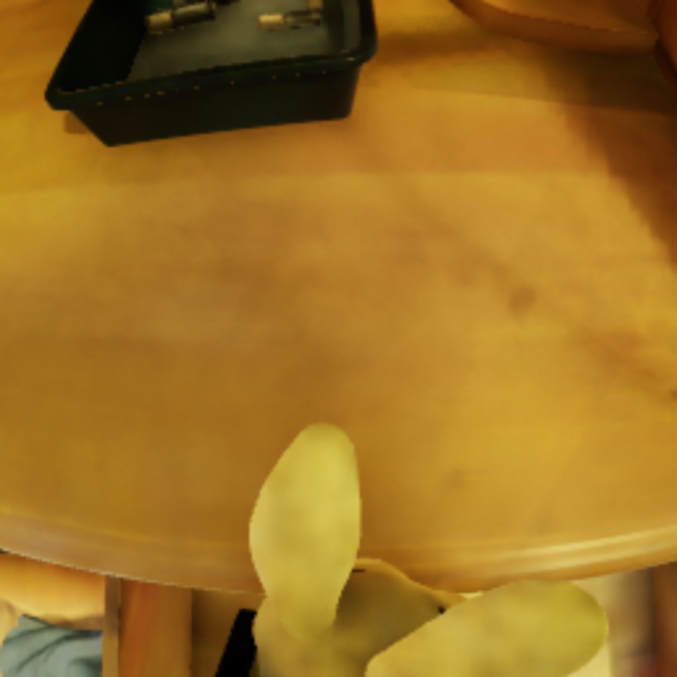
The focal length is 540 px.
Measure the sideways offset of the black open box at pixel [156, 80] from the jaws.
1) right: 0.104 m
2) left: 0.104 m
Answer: 2
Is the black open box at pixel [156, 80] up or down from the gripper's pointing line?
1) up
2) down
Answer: 1
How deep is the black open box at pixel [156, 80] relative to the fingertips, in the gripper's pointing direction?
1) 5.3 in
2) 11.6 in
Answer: 1
